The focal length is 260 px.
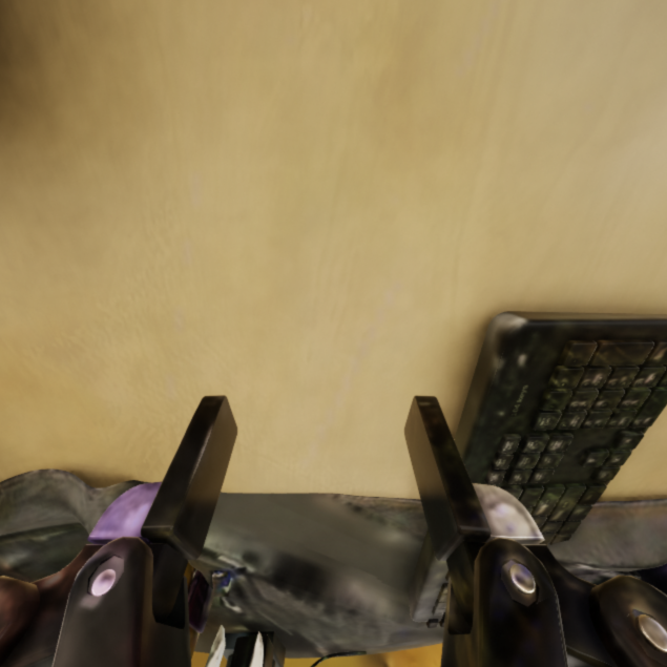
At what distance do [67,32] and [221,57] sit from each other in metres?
0.08

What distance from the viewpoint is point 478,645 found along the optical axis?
4.5 cm

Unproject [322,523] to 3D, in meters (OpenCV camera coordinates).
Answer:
(-0.014, 0.218, 0.309)

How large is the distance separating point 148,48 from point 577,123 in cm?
22.7

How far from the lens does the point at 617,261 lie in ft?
0.57

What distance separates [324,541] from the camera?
0.33m

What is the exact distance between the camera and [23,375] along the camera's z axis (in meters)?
0.22

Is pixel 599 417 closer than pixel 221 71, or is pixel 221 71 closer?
pixel 221 71

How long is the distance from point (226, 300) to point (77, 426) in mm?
208

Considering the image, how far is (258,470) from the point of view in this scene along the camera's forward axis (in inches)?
10.61

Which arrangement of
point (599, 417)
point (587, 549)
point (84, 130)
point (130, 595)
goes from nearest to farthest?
point (130, 595)
point (84, 130)
point (599, 417)
point (587, 549)

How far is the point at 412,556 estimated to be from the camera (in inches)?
13.30

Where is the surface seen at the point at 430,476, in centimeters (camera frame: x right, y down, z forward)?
(2.6, 3.9, 7.3)

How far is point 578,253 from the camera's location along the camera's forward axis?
0.563ft

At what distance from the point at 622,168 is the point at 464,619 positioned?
0.738ft

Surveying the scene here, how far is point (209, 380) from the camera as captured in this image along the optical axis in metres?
0.22

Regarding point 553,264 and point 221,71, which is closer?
point 221,71
